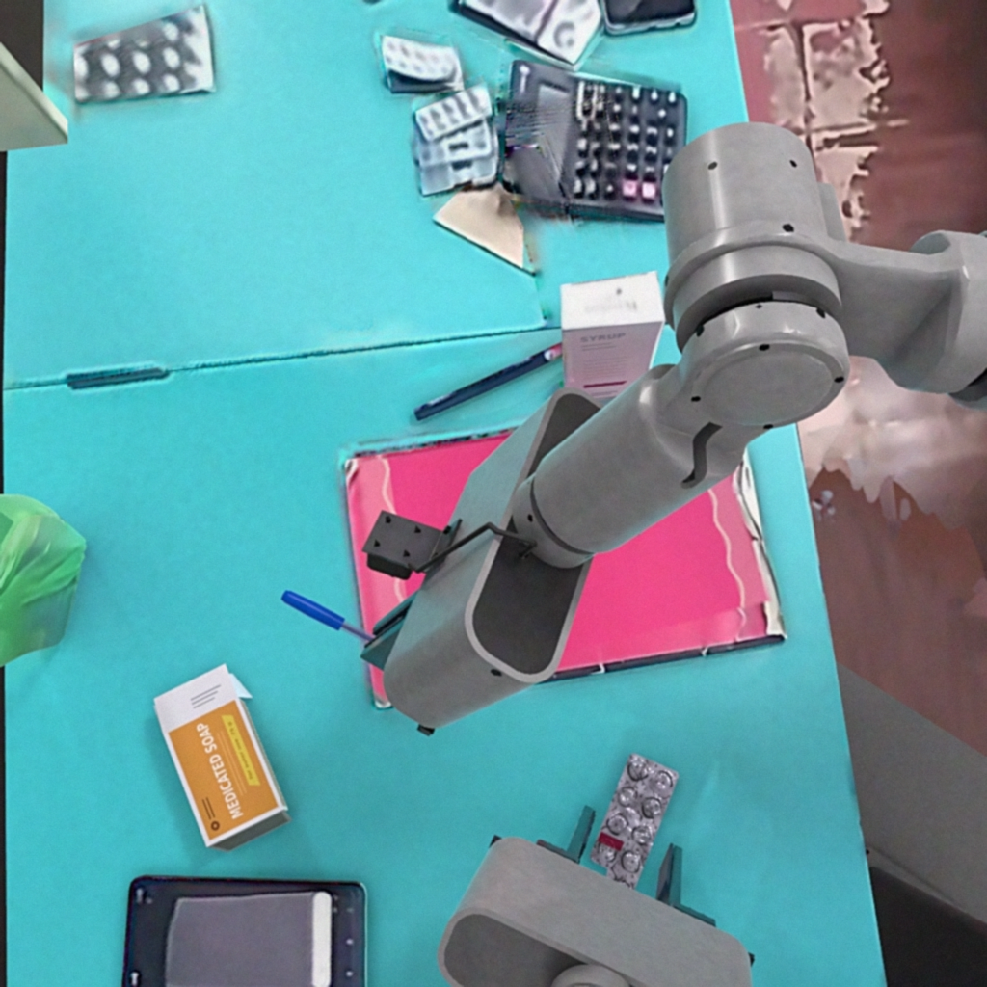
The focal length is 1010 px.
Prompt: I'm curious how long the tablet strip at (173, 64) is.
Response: around 11.8 centimeters

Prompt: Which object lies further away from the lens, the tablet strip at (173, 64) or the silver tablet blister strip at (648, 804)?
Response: the tablet strip

